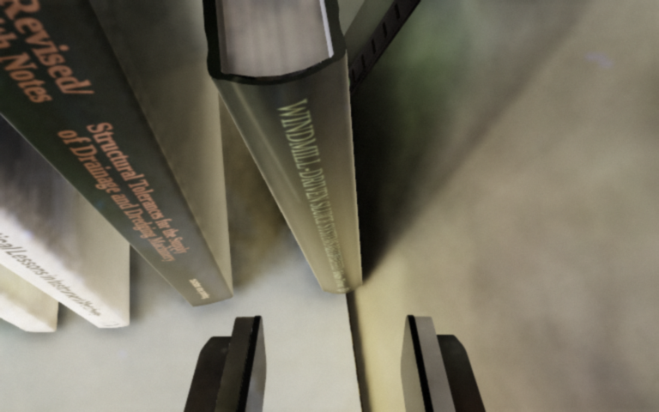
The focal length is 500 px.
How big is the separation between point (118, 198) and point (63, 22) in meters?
0.061

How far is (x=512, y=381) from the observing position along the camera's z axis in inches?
7.07

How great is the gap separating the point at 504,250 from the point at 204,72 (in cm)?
15.4

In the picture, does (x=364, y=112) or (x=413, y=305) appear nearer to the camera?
(x=413, y=305)

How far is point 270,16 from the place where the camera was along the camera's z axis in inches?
3.60

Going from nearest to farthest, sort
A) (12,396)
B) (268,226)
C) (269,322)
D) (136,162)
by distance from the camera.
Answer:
(136,162) → (12,396) → (269,322) → (268,226)

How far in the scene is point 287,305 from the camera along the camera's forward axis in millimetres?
282

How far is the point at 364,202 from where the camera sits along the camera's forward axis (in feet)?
0.966

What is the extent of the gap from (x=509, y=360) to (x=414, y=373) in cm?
8.1

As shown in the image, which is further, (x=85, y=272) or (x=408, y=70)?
(x=408, y=70)

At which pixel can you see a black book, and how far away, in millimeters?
[303,78], 84 millimeters

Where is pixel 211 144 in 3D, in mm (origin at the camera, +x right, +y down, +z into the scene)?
(-55, -28, 230)

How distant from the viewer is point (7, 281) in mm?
171

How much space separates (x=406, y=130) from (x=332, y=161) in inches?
5.55

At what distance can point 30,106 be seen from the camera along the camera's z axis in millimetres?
83

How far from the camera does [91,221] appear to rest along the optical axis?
0.180 meters

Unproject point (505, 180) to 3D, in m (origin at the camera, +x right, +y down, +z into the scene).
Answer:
(0.066, -0.009, 0.185)

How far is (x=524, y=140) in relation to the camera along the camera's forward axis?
6.94 inches
